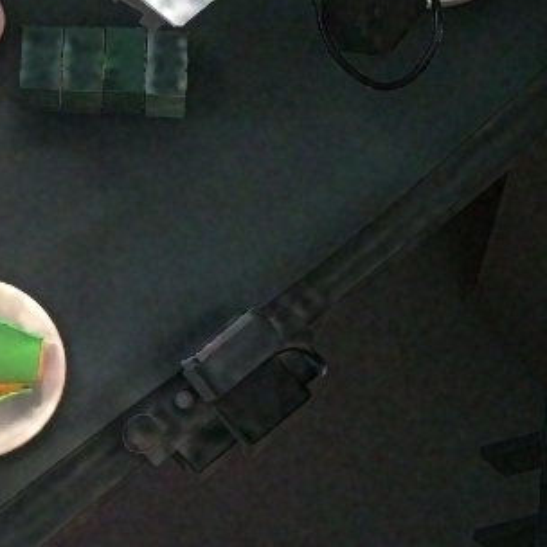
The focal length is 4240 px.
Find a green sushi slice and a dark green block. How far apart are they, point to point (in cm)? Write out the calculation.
Green sushi slice: pixel (89, 90), depth ≈ 223.5 cm
Dark green block: pixel (168, 69), depth ≈ 223.6 cm
Gap in the image plane ≈ 4.3 cm
Depth gap = 223.6 − 223.5 = 0.1 cm
Straight-line distance = √(gap in the image plane² + depth gap²) = √(4.3² + 0.1²) = 4.3 cm
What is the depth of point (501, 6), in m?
2.281
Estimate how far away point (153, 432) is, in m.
2.193
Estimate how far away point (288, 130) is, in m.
2.263
